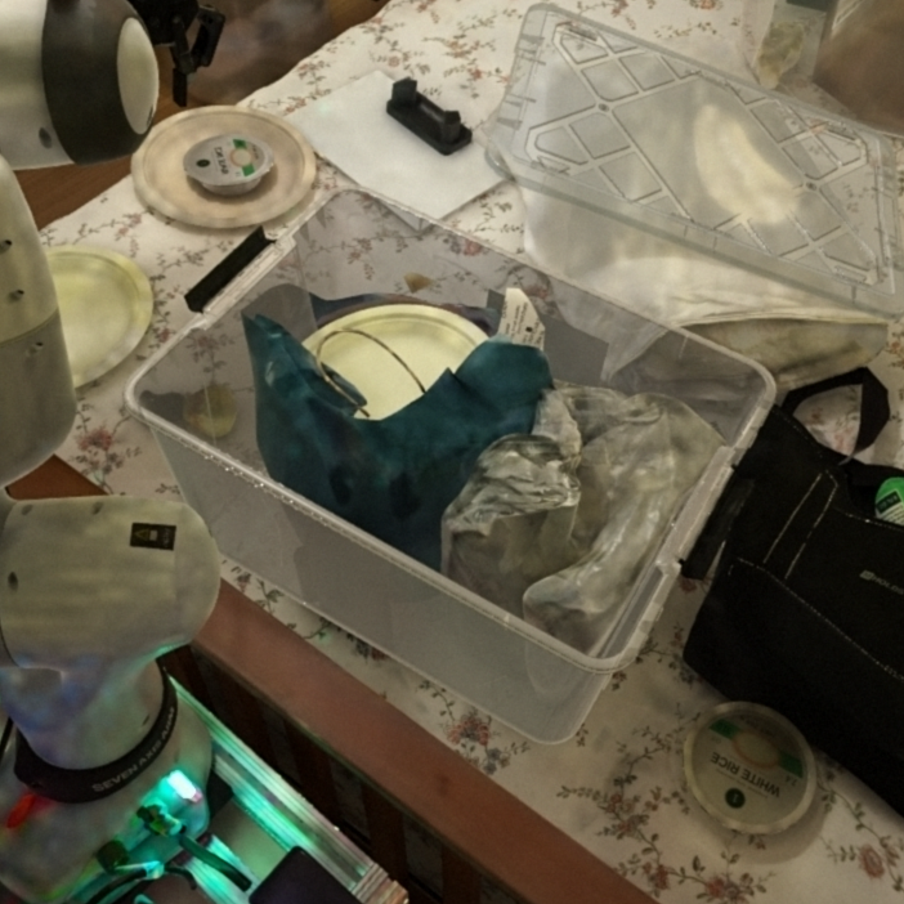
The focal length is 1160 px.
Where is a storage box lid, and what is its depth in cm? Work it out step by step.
Position in the image: (581, 141)
Edges: (506, 83), (901, 232)
Size in pixels = √((901 − 506)² + (232 − 83)²) = 422 px
Physical size ≈ 53.8 cm
Distance = focal length × physical size / size in pixels = 1160 × 53.8 / 422 = 147.9 cm
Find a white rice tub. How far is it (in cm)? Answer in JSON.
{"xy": [765, 775], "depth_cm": 109.5}
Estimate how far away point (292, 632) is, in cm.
109.3
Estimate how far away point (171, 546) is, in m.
0.743
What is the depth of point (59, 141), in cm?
67.5
